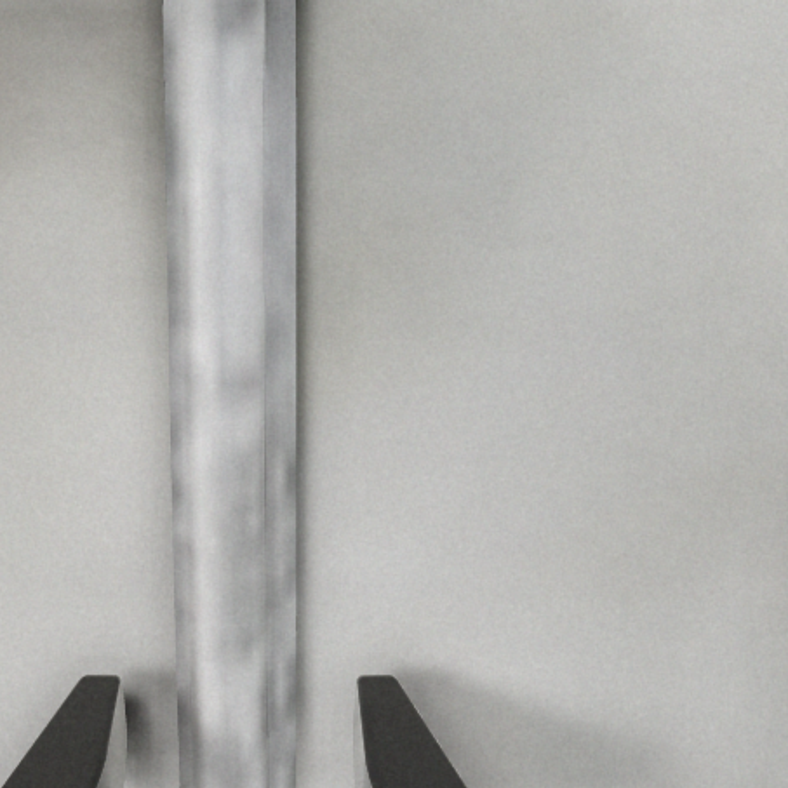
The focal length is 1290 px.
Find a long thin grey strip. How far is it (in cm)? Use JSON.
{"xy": [206, 273], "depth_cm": 12.1}
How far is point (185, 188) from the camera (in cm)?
12.1
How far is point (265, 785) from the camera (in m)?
0.138
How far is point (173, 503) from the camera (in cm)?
13.1
